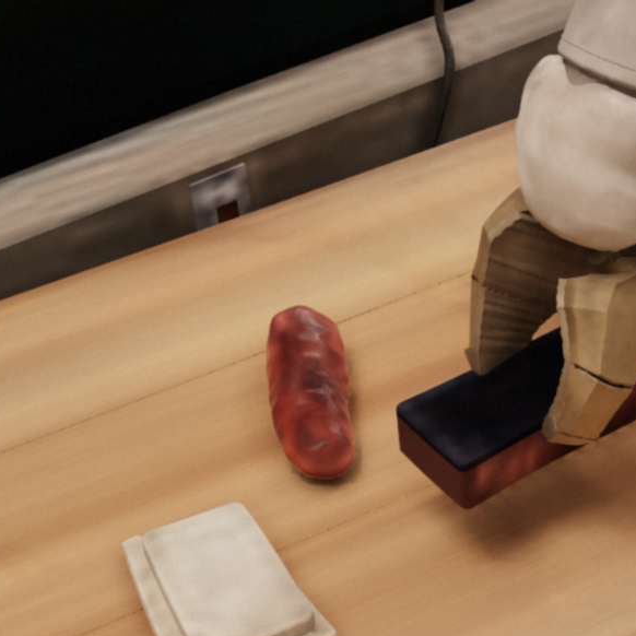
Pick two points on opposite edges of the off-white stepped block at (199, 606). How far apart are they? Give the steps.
Real span ≈ 7.0 cm
Edge pixels: (150, 628), (288, 570)
Span in the image = √((288 − 150)² + (628 − 570)²) = 150 px
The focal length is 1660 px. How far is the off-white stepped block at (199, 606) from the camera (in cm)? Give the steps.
Depth = focal length × real span ÷ span in the image = 1660 × 7.0 ÷ 150 = 77.5 cm
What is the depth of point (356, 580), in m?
0.811
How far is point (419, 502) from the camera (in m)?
0.854
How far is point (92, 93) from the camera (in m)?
1.315
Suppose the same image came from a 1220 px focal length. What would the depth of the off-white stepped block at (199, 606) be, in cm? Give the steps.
Depth = focal length × real span ÷ span in the image = 1220 × 7.0 ÷ 150 = 56.9 cm
